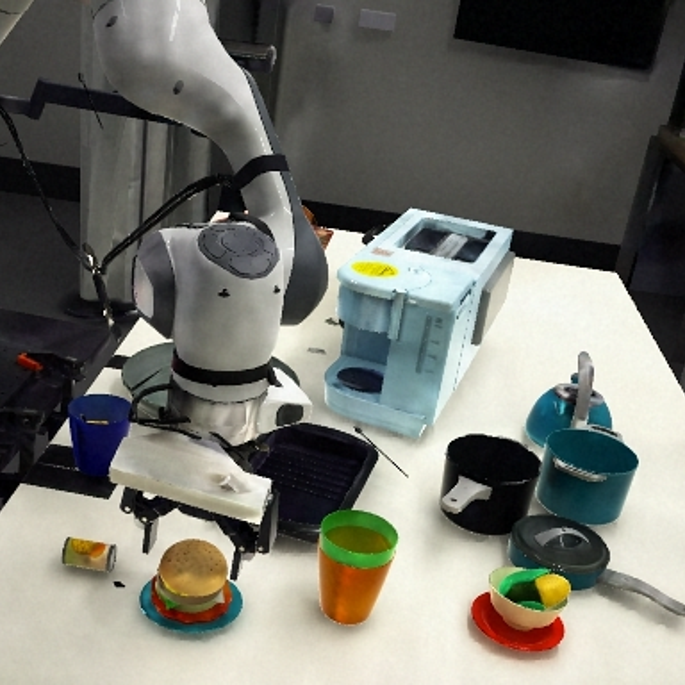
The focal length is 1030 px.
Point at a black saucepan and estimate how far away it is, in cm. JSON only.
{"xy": [480, 503], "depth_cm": 119.5}
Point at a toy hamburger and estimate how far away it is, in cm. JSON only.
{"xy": [197, 559], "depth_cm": 99.5}
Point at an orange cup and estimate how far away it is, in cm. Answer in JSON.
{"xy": [352, 584], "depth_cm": 100.1}
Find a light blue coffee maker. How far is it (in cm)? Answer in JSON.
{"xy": [425, 329], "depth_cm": 135.8}
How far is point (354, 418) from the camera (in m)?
1.444
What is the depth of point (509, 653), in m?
1.027
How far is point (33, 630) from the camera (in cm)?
97.0
